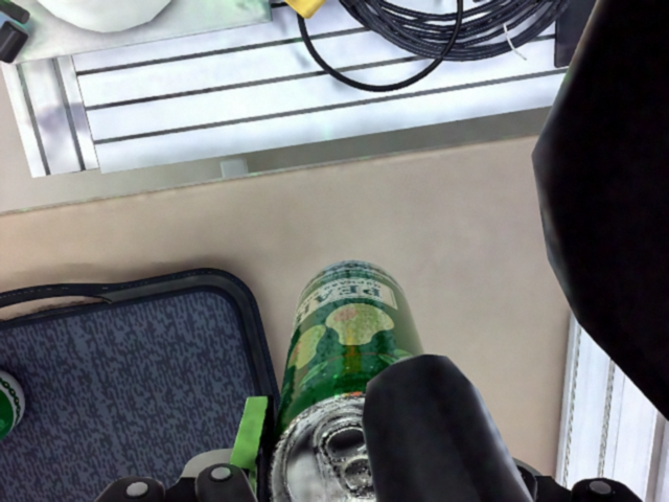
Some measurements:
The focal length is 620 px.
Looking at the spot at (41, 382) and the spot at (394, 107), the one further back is the spot at (394, 107).
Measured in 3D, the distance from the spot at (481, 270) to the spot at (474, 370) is 7.5cm.
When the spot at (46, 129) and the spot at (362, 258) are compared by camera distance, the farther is the spot at (46, 129).
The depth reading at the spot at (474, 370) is 44.4cm.
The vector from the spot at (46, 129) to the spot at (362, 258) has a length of 31.3cm.
